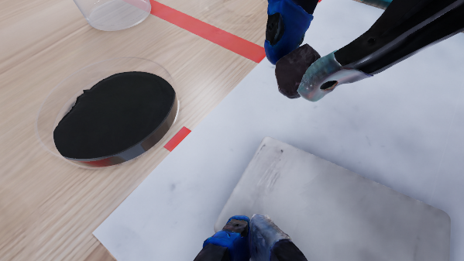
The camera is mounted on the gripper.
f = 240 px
Relative to where the jaws point in the wrist view, the petri dish at 87,121 is 1.0 inches up.
Along the tool axis, the petri dish at 87,121 sits beyond the tool tip by 2.5 inches.
The lateral shift required before the jaws line up with the petri dish at 87,121 is 4.4 inches to the left.
In the eye-in-hand camera, the up/down gap between the gripper's aim and point 456,169 is 0.2 inches up.
Moving straight along its axis, the tool tip reaches the level of point 196,191 after 1.0 inches.
Point 456,169 lies ahead of the gripper tips, along the gripper axis, by 1.3 inches.
The left/right displacement of point 456,169 relative to the tool tip is 4.9 inches to the right.
